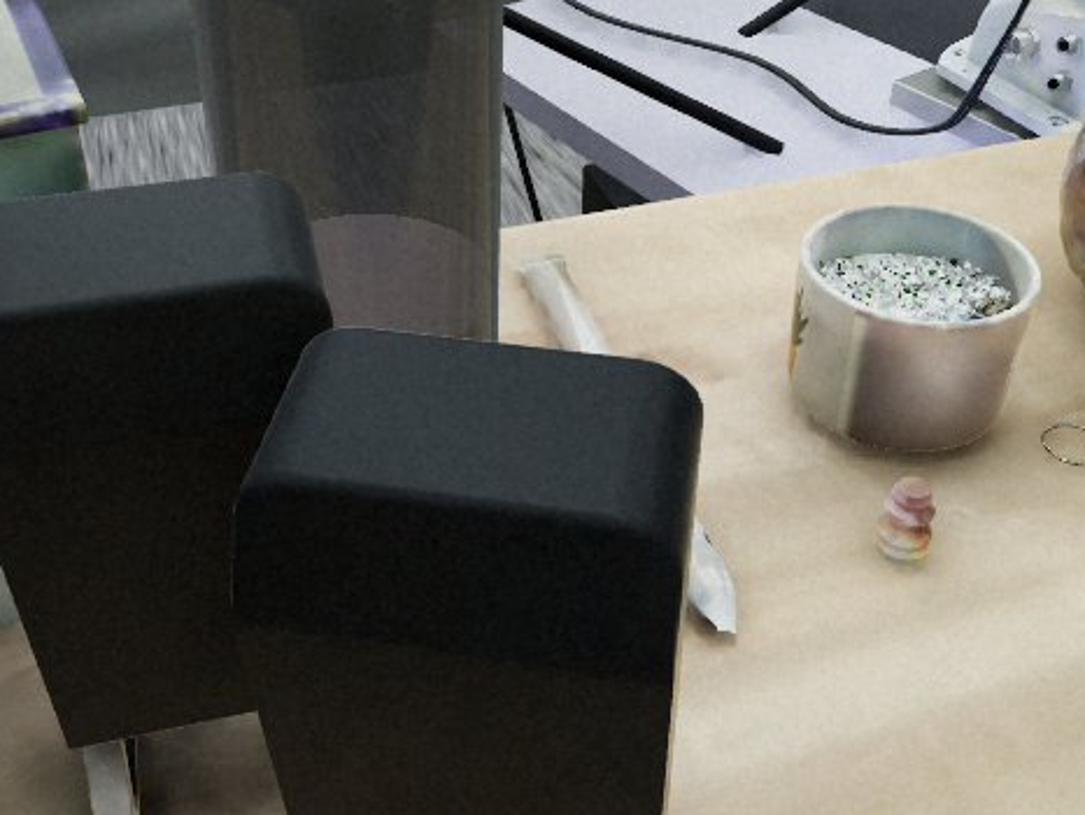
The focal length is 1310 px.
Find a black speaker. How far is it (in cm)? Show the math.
Position in the image: (457, 725)
Endpoints: (244, 666), (677, 705)
Apparent size = √((677 − 244)² + (705 − 666)²) = 435 px
Actual size ≈ 6.9 cm
Depth = focal length × actual size / apparent size = 1310 × 6.9 / 435 = 20.8 cm
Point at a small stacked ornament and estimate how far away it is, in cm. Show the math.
Position in the image: (890, 534)
Endpoints: (899, 563), (910, 477)
Apparent size = √((910 − 899)² + (563 − 477)²) = 87 px
Actual size ≈ 2.7 cm
Depth = focal length × actual size / apparent size = 1310 × 2.7 / 87 = 40.7 cm
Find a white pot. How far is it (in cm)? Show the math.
Position in the image: (911, 331)
Endpoints: (794, 308), (1021, 346)
Apparent size = √((1021 − 794)² + (346 − 308)²) = 230 px
Actual size ≈ 7.5 cm
Depth = focal length × actual size / apparent size = 1310 × 7.5 / 230 = 42.7 cm
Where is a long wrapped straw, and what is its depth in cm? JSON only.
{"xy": [557, 296], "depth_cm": 50.8}
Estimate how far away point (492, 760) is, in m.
0.216
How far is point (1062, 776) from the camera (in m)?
0.345
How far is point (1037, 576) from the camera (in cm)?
40.4
